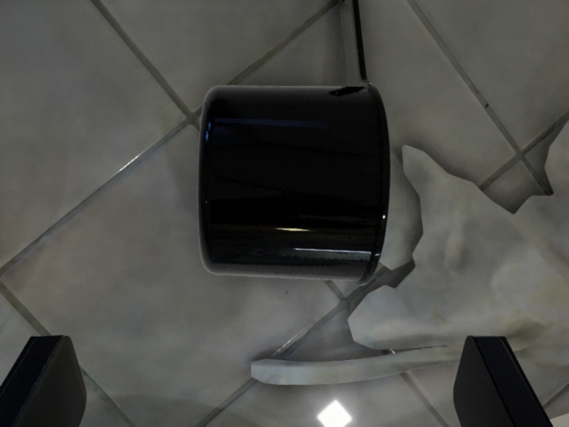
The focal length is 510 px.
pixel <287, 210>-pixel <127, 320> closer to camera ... Pixel <287, 210>.
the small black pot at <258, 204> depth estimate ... 16.0 centimeters.
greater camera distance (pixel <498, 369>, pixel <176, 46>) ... Pixel <176, 46>.
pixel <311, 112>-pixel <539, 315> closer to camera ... Pixel <311, 112>.
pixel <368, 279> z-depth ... 18.1 centimeters.
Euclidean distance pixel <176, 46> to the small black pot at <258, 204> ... 10.1 centimeters.
